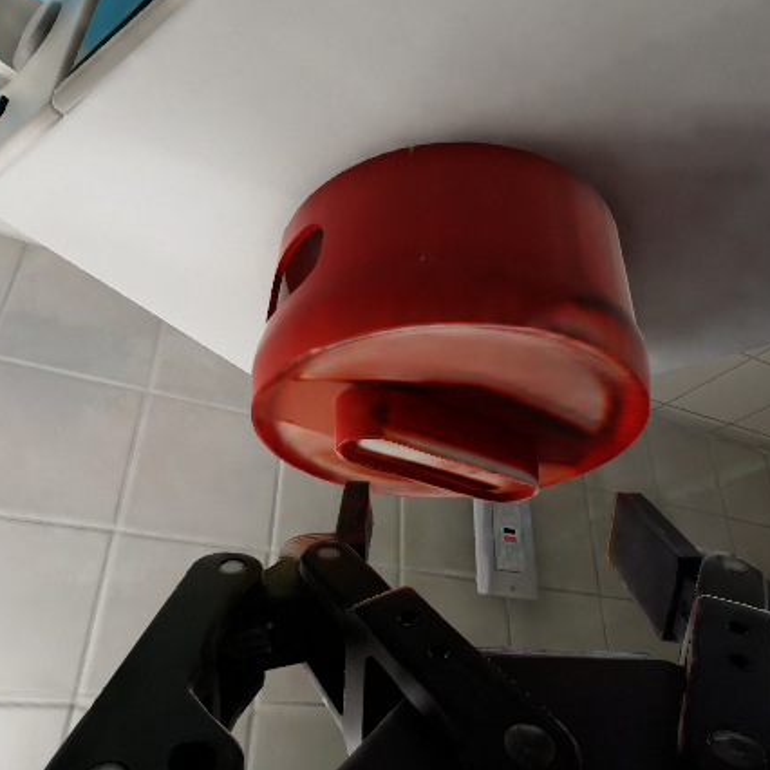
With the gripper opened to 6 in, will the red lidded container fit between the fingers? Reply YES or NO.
YES
